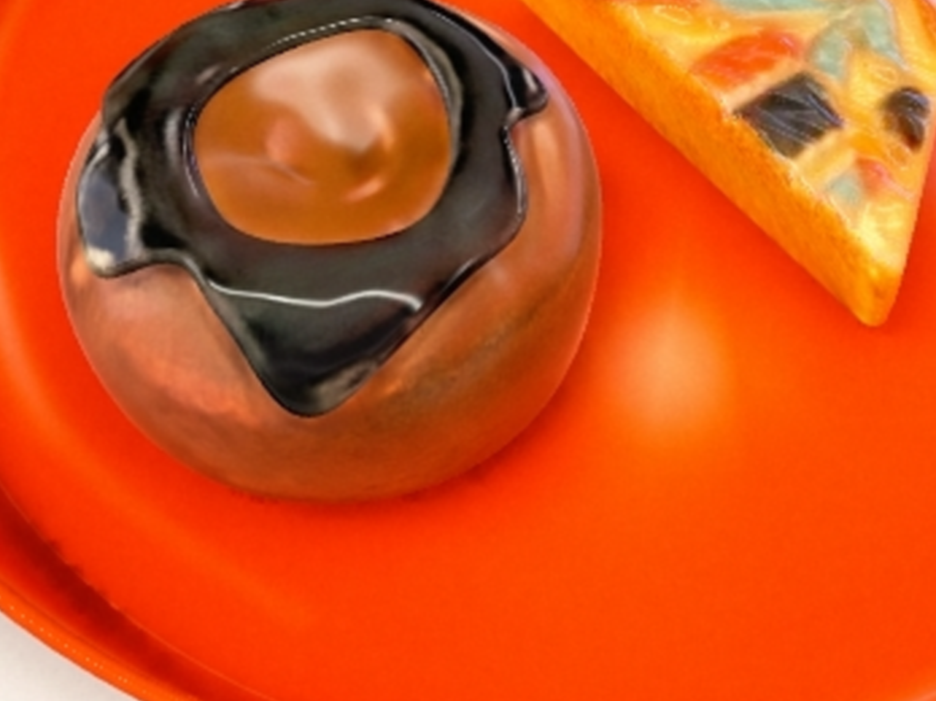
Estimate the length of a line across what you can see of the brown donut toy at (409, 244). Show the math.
True size ≈ 5.5 cm
Endpoints: (56, 244), (600, 244)
Size in the image = 600 - 56 = 544 px
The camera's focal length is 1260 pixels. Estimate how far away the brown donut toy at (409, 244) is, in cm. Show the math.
Distance = focal length * true size / size in the image = 1260 * 5.5 / 544 = 12.7 cm
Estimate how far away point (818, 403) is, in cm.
14.1
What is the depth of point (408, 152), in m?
0.132
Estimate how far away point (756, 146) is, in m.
0.147
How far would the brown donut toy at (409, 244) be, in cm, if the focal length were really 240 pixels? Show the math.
Distance = focal length * true size / size in the image = 240 * 5.5 / 544 = 2.4 cm
